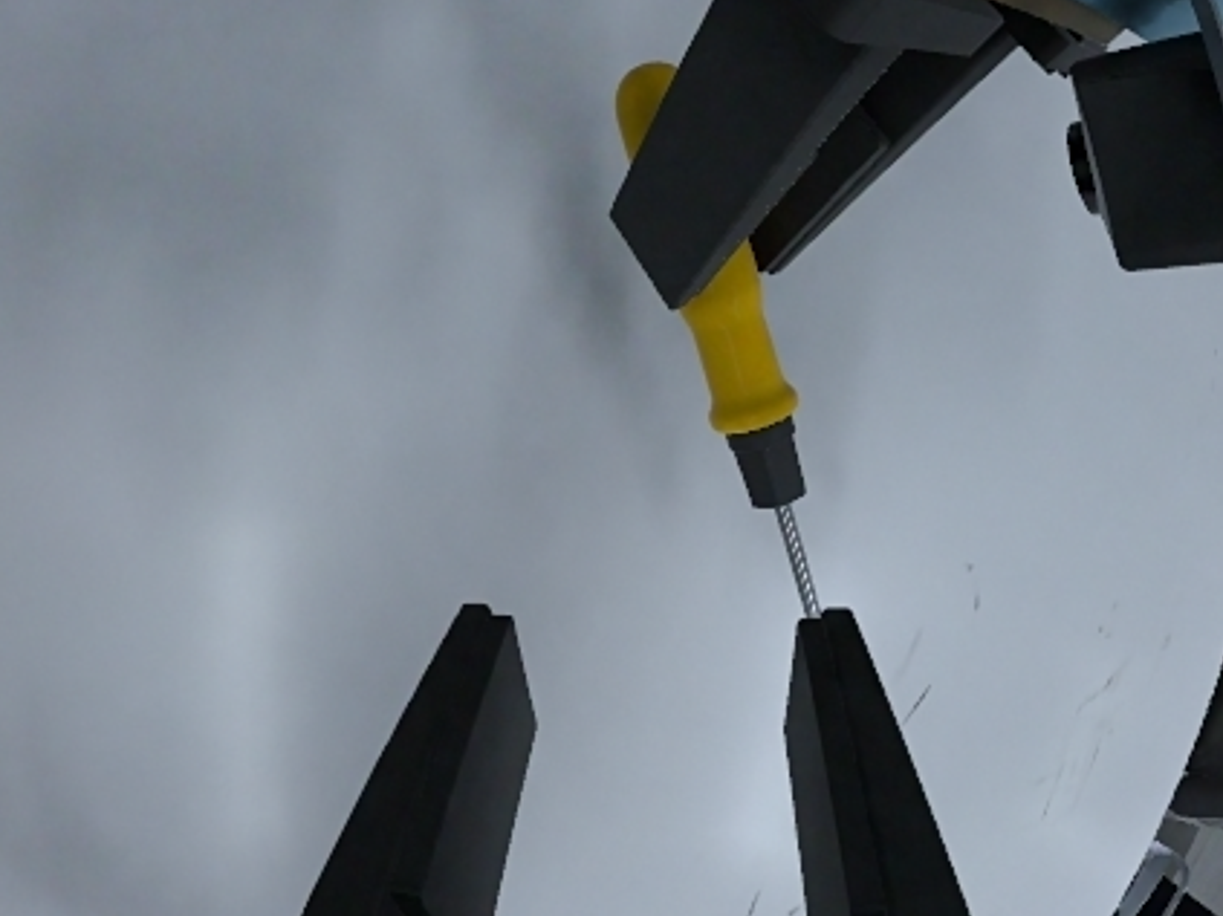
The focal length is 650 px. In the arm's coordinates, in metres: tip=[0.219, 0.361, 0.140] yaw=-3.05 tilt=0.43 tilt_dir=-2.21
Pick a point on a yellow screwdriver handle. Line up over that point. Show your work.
Yellow screwdriver handle: pixel (735, 301)
Going straight down, the gripper lands at: (571, 518)
Gap right in the image ≈ 0.024 m
Gap up in the image ≈ 0.054 m
Image right, in the arm's axes = (cos(yaw), sin(yaw)) = (cos(-3.05), sin(-3.05)) = (-0.996, -0.091)
Image up, in the arm's axes = (-sin(yaw), cos(yaw)) = (0.091, -0.996)
Move = gap right × image right + gap up × image up = 0.024 × (-0.996, -0.091) + 0.054 × (0.091, -0.996) = (-0.019, -0.056) m
Target = tip + move = (0.219, 0.361) + (-0.019, -0.056) = (0.200, 0.305) m
Length of the move = √((-0.019)² + (-0.056)²) = 0.059 m
Lined up before moving (within 0.02 m)? 0.059 ≥ 0.02, so no
